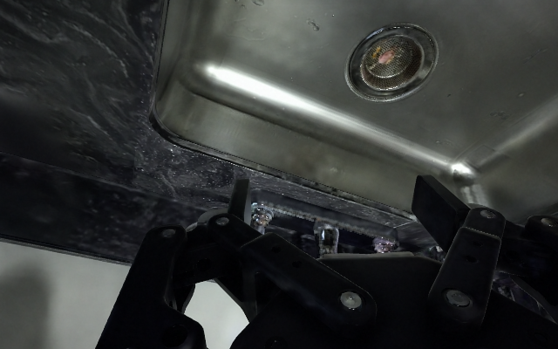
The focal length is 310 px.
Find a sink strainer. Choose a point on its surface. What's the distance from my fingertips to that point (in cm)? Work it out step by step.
Where the fingertips would meet: pixel (328, 183), depth ≈ 17.3 cm
Sink strainer: pixel (376, 75), depth ≈ 44.8 cm
Ahead = object depth - fingertip depth = 44.8 - 17.3 = 27.5 cm
Right of the fingertips ≈ 11.4 cm
Down from the fingertips ≈ -14.9 cm
Distance = sqrt(ahead^2 + right^2 + down^2) = sqrt(27.5^2 + 11.4^2 + (-14.9)^2) = 33.3 cm
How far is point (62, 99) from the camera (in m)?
0.307
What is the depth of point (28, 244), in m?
0.347
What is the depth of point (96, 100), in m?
0.305
